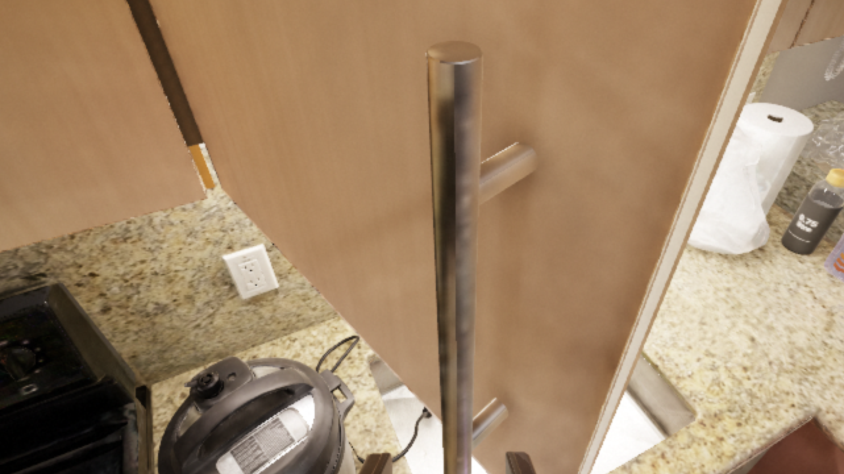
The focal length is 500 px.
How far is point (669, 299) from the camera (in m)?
1.120
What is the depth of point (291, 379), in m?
0.668
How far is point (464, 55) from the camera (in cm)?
9.7
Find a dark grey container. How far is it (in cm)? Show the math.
Pixel: (798, 238)
Endpoints: (794, 252), (834, 185)
Size in the image = sqrt((834 - 794)^2 + (252 - 185)^2) = 78 px
True size ≈ 19.3 cm
Distance from the camera = focal length * true size / size in the image = 500 * 19.3 / 78 = 123.7 cm
